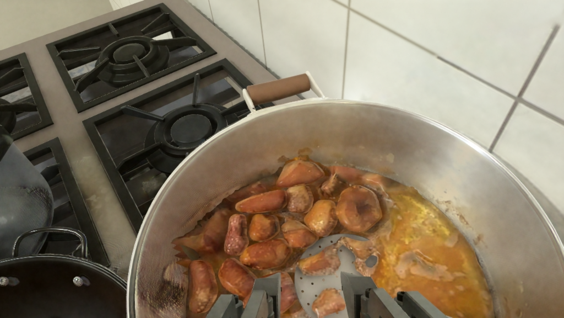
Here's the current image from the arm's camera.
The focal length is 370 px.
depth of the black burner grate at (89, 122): 26.3 in
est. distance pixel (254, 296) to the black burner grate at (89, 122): 25.1 in
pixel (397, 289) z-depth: 14.4 in
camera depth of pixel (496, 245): 14.9 in
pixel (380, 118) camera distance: 17.4 in
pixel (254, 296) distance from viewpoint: 5.7 in
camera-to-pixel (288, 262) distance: 16.7 in
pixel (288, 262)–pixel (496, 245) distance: 8.7 in
